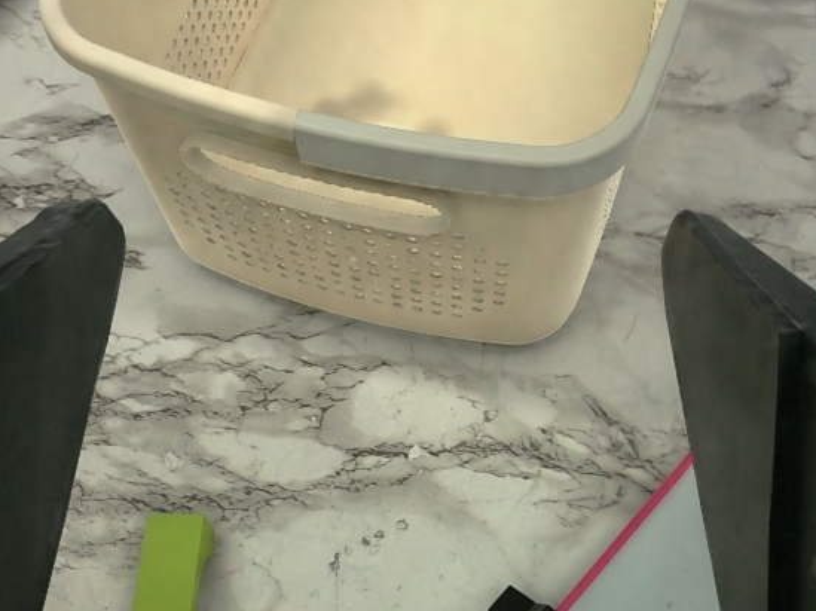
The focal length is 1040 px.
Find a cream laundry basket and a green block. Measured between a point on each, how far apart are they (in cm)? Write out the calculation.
Cream laundry basket: pixel (391, 156), depth ≈ 39.9 cm
Green block: pixel (180, 541), depth ≈ 48.1 cm
Gap in the image plane ≈ 20.2 cm
Depth gap = 48.1 − 39.9 = 8.2 cm
Distance = √(gap in the image plane² + depth gap²) = √(20.2² + 8.2²) = 21.8 cm
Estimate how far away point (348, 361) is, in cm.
56.0
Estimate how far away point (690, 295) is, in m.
0.138
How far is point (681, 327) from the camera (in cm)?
14.3
